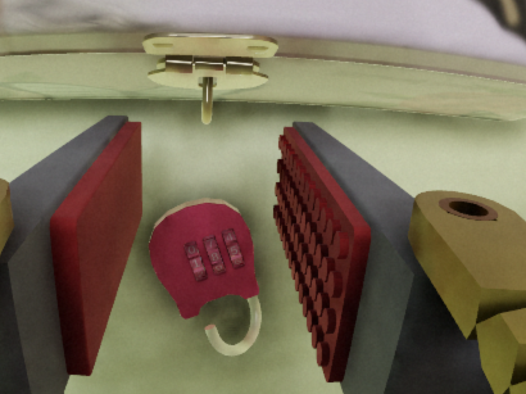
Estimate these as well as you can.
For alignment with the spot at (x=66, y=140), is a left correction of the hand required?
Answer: Yes
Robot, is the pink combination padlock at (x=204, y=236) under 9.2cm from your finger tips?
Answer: Yes
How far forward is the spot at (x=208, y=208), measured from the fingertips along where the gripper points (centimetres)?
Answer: 3.5cm
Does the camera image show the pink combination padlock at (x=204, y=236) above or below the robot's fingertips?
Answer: Below
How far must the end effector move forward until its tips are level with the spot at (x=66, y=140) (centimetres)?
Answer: 5.3cm
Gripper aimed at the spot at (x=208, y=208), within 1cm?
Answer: No
